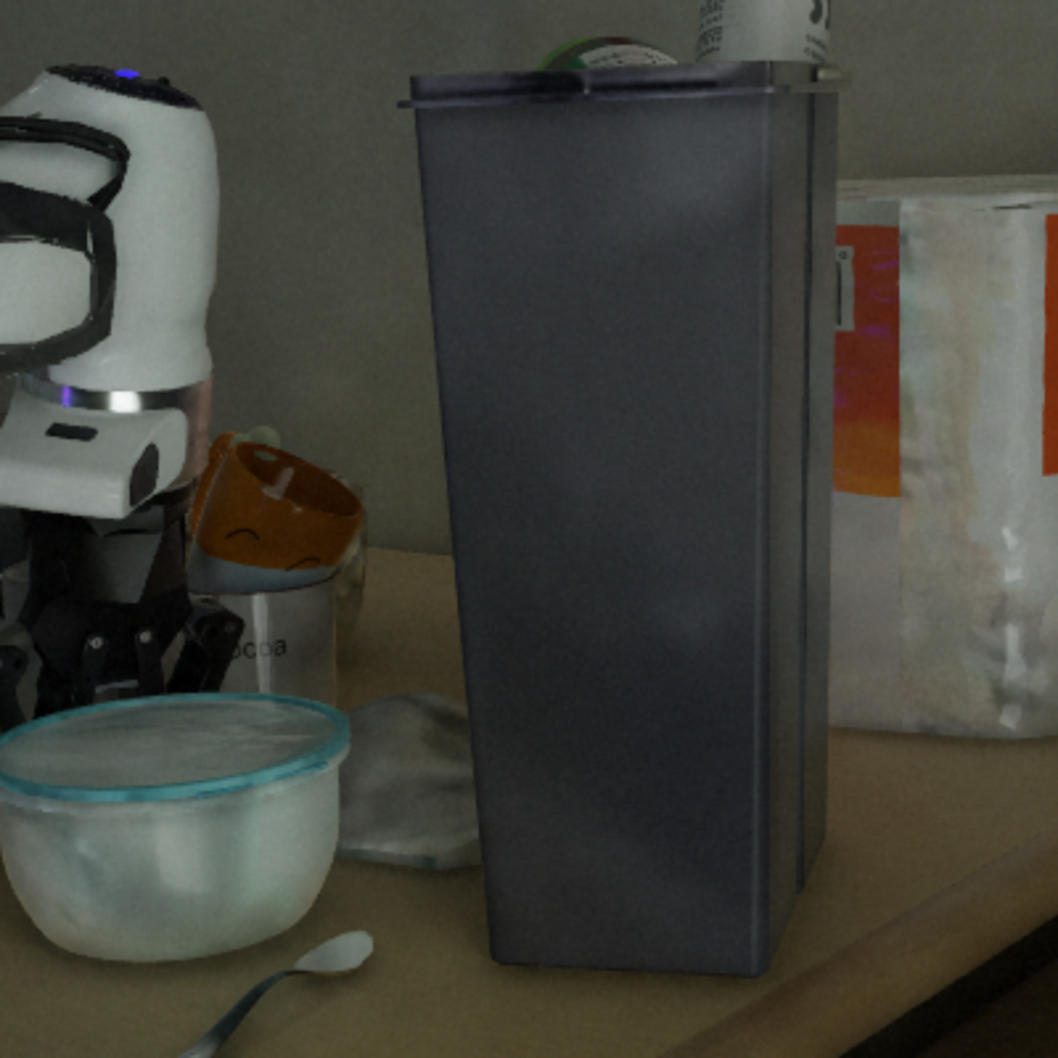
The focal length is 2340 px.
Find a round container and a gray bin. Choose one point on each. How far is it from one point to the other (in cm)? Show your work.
Round container: at (104, 868), depth ≈ 94.1 cm
Gray bin: at (567, 276), depth ≈ 88.2 cm
Offset in the image plane ≈ 29.7 cm
Depth offset = 94.1 − 88.2 = 5.9 cm
Distance = √(offset in the image plane² + depth offset²) = √(29.7² + 5.9²) = 30.3 cm
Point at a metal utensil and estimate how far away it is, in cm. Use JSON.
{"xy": [347, 958], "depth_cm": 95.6}
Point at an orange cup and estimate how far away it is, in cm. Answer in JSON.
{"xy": [260, 501], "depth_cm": 128.6}
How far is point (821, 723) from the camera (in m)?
1.062
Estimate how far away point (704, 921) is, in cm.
92.4
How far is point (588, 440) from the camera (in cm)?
89.4
